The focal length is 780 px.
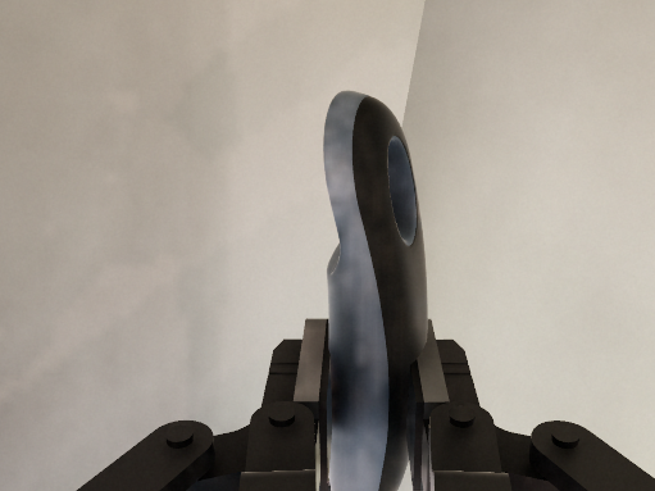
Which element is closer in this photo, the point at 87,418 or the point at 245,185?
the point at 87,418

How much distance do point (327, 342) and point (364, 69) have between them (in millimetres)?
135

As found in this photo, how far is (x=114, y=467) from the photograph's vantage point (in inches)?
5.35

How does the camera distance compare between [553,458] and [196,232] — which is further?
[196,232]

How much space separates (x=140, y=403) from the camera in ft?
0.700

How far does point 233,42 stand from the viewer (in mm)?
187

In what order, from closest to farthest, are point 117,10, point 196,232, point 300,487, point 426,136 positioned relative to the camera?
1. point 300,487
2. point 117,10
3. point 196,232
4. point 426,136

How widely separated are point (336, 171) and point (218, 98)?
64mm

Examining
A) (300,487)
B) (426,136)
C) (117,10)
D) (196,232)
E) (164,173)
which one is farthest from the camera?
(426,136)

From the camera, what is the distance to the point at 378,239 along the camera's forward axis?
0.143 metres

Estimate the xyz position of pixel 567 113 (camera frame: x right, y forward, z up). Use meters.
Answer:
(0.097, 0.313, 0.054)

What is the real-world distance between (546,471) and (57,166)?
0.342 ft

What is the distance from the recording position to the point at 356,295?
5.98 inches

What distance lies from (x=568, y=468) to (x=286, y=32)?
13.4cm

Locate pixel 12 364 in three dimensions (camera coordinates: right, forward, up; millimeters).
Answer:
(-62, 155, -23)

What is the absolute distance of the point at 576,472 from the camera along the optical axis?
13.2 cm

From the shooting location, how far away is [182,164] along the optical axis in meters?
0.187

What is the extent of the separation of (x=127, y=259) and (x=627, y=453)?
0.314 m

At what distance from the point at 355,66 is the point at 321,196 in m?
0.049

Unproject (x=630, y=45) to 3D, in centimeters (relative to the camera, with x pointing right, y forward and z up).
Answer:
(11.3, 28.7, 7.5)

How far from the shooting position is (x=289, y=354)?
0.178 metres

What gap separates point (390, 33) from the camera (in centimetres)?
29.0

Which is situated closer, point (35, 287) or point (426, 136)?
point (35, 287)
